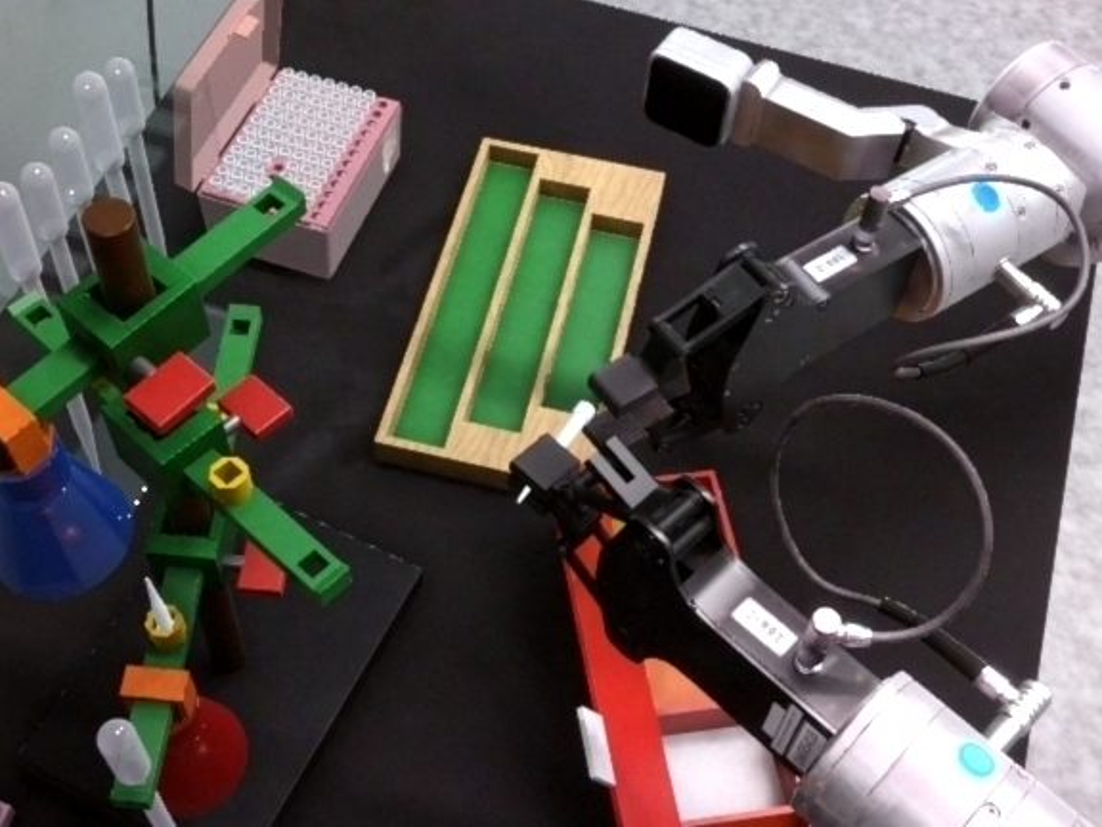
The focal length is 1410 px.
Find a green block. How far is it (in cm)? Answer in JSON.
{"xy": [94, 330], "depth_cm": 44.2}
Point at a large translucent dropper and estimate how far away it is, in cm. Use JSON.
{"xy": [90, 113], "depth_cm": 60.1}
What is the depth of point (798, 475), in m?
0.763
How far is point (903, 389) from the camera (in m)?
0.800
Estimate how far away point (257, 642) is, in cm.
67.7
